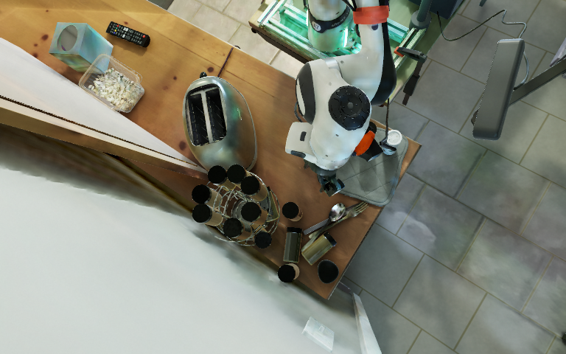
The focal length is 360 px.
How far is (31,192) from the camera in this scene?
1.428ft

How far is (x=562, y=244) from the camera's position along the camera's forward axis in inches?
65.03

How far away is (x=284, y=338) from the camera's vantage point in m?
0.495

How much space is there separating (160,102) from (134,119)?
10.2cm

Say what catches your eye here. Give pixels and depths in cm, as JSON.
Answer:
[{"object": "silver toaster", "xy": [207, 107], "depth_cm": 92.3}, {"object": "blue tissue box", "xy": [65, 43], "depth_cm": 116.9}]

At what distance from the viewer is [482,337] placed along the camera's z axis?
1.624 meters

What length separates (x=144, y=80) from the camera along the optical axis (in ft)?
3.885

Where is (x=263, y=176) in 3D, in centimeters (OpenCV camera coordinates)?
(-5.7, -0.1, 104.5)

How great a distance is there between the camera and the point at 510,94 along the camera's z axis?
55.5 centimetres

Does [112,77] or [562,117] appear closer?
[112,77]

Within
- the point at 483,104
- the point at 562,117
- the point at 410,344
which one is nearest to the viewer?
the point at 483,104

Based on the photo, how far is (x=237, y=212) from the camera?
1.025 metres

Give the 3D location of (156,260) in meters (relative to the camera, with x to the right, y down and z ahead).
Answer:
(-0.172, 0.114, 0.483)

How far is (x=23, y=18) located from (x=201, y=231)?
45.15 inches

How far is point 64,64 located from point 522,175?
205.1 centimetres

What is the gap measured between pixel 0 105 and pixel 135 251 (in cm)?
24.3

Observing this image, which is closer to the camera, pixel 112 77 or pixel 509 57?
pixel 509 57

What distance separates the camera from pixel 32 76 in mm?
792
